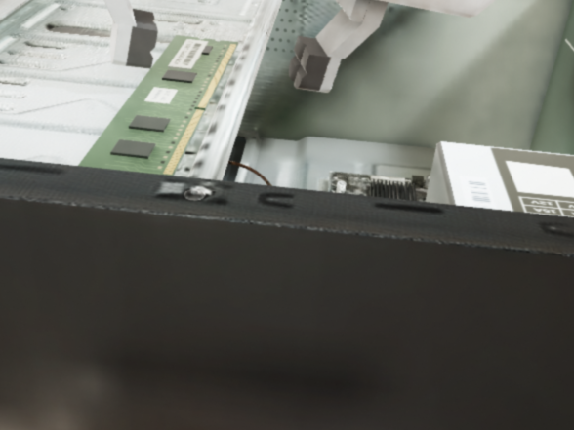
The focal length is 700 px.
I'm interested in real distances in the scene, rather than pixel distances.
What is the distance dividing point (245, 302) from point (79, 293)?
0.048 m

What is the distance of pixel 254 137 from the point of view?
2.019 feet

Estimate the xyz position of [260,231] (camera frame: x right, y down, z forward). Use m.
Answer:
(-0.007, 0.004, 0.189)

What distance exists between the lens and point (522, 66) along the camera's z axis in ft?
1.884

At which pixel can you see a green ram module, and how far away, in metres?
(178, 87), 0.282 metres

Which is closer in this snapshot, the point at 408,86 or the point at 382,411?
the point at 382,411

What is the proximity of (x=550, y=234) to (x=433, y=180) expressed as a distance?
0.079m

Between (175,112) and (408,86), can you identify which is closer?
(175,112)

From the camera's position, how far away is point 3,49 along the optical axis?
311 mm

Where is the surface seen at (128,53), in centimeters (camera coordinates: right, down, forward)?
(-5.9, -6.1, 26.2)

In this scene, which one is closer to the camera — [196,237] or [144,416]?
[196,237]

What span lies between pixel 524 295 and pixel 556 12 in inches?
16.78

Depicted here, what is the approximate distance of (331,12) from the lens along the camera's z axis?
0.564m

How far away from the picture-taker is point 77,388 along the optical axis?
8.99 inches

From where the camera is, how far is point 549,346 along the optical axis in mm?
203

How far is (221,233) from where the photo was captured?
0.191m

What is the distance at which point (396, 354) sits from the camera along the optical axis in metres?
0.210

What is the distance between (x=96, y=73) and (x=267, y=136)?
0.343 metres
